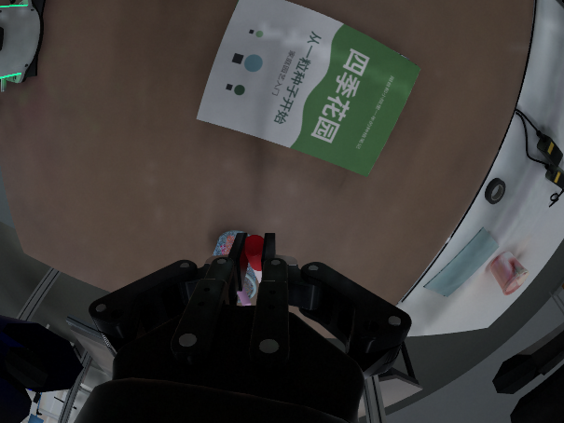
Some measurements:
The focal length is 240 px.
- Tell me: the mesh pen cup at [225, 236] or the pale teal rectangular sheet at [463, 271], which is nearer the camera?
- The mesh pen cup.
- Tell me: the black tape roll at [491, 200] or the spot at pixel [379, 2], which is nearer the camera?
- The spot at pixel [379, 2].
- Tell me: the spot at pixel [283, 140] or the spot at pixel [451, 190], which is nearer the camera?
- The spot at pixel [283, 140].
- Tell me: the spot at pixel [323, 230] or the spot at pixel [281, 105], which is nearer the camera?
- The spot at pixel [281, 105].
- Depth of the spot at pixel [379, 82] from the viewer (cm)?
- 25.2 cm.
